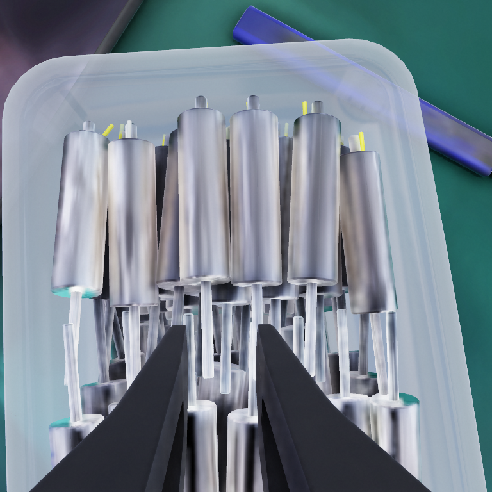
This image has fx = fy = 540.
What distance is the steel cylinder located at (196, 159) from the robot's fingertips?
about 0.061 m
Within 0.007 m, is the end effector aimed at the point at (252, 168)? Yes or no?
no
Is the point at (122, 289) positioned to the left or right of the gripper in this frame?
left
